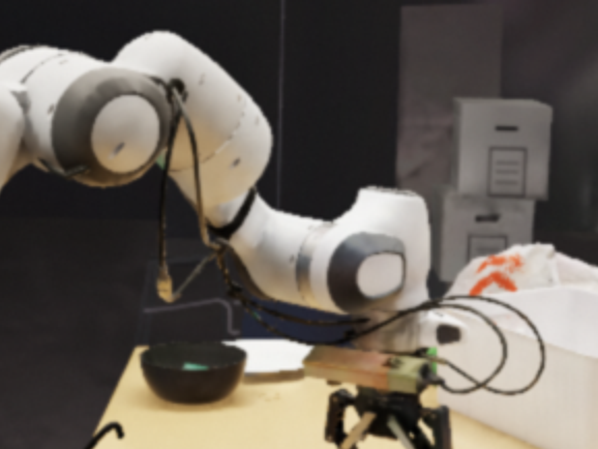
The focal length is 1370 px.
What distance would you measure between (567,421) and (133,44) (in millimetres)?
919

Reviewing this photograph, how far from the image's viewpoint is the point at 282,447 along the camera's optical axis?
6.390 feet

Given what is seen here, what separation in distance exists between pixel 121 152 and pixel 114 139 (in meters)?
0.01

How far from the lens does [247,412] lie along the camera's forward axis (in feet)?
6.92

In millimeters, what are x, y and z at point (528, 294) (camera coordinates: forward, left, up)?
(2251, -375, -114)

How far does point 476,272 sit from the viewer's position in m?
2.48

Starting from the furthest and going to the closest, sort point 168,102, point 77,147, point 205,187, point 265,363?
1. point 265,363
2. point 205,187
3. point 168,102
4. point 77,147

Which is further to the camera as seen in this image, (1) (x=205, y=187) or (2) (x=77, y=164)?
(1) (x=205, y=187)

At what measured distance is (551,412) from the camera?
192.5cm

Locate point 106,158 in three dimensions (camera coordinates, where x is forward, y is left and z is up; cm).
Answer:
(115.8, 16.3, 5.6)

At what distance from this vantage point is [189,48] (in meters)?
1.28

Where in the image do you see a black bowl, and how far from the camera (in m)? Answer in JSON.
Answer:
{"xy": [164, 361], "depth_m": 2.238}

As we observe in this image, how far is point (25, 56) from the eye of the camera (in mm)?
1242

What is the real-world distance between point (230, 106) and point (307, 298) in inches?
11.13

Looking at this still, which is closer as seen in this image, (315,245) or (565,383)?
(315,245)

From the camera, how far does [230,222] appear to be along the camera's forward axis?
1.48 meters

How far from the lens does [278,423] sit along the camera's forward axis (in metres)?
2.06

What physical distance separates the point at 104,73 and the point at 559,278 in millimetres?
1405
